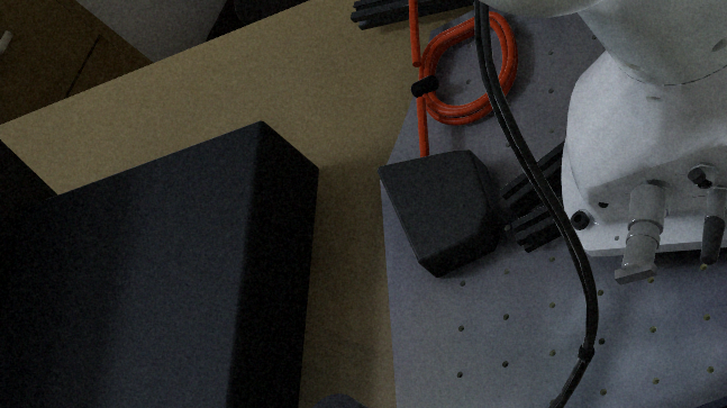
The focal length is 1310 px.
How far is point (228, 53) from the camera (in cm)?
136.0
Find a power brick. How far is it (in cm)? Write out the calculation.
Position in the image: (441, 204)
Edges: (401, 225), (493, 184)
Span in pixels = √((493 - 401)² + (225 - 184)²) = 101 px
Physical span ≈ 8.2 cm
Depth = focal length × physical span / span in pixels = 1310 × 8.2 / 101 = 106.4 cm
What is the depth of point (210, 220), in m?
1.123
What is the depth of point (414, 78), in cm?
119.2
